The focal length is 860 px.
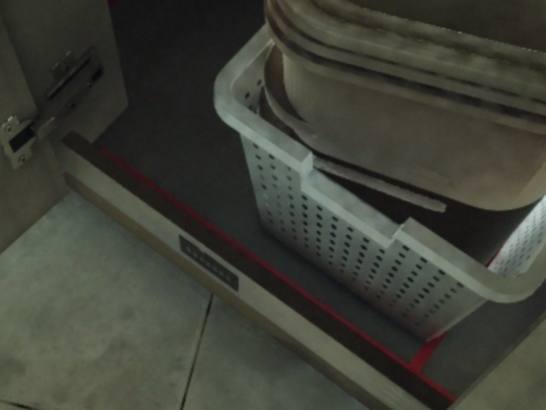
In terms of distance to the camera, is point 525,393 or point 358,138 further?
point 358,138

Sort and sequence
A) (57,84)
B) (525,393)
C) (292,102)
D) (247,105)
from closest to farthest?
(525,393) → (292,102) → (247,105) → (57,84)

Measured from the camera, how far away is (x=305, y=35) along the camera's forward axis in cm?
48.1

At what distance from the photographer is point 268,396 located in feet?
2.526

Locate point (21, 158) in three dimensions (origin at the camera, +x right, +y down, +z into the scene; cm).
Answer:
(-20.5, -3.8, 69.2)

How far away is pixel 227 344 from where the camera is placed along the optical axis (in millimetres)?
789

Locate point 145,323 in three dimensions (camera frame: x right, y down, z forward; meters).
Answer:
(-0.119, 0.110, 0.795)

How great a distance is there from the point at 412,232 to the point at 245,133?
12.8cm

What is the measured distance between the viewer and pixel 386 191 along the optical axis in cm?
60.0

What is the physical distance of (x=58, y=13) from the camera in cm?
64.0

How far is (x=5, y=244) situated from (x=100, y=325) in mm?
114

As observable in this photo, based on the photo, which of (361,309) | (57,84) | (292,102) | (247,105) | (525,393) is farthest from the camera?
(361,309)

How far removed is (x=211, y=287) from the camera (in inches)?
31.34

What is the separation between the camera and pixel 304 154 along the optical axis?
55.6cm

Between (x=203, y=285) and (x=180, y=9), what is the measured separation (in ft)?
0.940

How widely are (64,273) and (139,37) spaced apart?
24.9 centimetres

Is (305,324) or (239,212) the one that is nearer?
(305,324)

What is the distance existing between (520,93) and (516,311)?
0.342 metres

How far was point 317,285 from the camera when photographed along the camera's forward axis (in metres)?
0.753

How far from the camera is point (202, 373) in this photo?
77.6 cm

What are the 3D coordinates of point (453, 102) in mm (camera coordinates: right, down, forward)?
(99, -56, 481)

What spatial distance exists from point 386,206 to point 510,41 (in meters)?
0.185

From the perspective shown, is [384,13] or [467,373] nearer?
[384,13]
